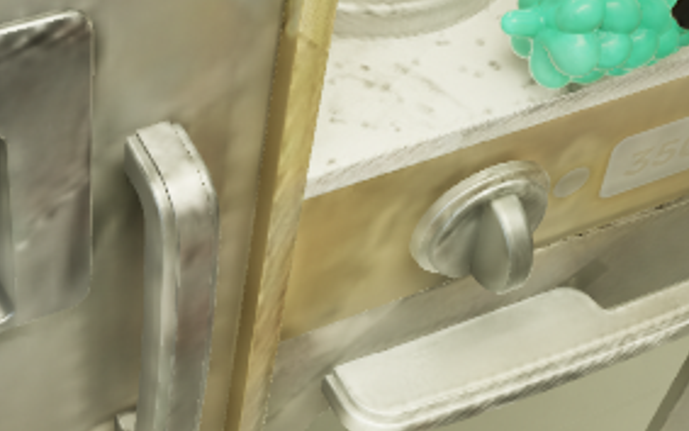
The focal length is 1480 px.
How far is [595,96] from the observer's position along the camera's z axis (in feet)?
1.728

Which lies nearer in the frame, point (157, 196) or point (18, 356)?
point (157, 196)

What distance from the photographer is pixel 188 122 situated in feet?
1.419

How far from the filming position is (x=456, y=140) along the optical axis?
50.2 cm

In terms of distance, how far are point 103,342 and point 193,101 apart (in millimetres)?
109

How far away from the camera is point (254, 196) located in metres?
0.477

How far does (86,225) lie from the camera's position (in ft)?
1.434

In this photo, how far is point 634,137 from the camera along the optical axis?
56.8cm

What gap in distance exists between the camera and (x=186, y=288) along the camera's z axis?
1.421 ft

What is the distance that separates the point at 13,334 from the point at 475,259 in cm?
17.4

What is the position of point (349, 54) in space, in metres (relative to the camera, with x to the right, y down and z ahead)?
(0.002, -0.055, 0.514)

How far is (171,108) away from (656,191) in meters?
0.259

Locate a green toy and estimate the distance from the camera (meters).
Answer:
(612, 37), 0.495 meters

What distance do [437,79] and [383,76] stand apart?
1.9 centimetres

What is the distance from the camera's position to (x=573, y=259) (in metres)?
0.619

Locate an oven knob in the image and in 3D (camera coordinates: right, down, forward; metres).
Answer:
(488, 237), at (0.051, 0.008, 0.530)

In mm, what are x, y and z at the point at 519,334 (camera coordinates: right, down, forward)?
(72, 49, 611)

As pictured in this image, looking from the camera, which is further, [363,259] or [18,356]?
[363,259]

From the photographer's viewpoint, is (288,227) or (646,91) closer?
(288,227)
